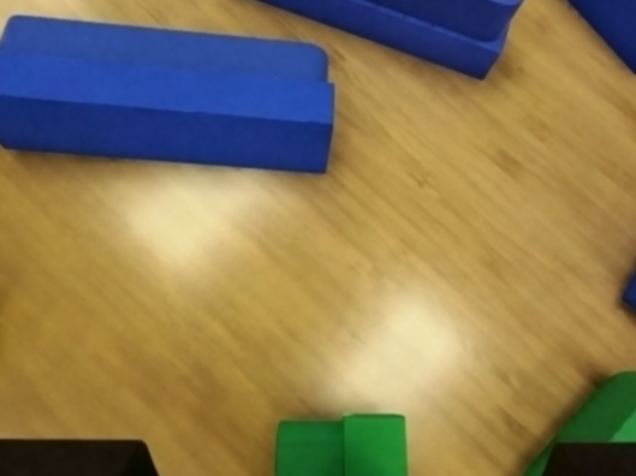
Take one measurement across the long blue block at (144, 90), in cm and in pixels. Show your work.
True size ≈ 4.9 cm
Opposite edges: (138, 159), (150, 27)
Size in pixels = √((150 − 138)² + (159 − 27)²) = 133 px
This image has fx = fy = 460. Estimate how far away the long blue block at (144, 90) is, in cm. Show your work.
Distance = focal length × true size / size in pixels = 460 × 4.9 / 133 = 16.9 cm
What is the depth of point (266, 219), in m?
0.187
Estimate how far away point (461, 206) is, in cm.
19.5
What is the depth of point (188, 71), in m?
0.164
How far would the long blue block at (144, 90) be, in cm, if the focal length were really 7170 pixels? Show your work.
Distance = focal length × true size / size in pixels = 7170 × 4.9 / 133 = 264.2 cm
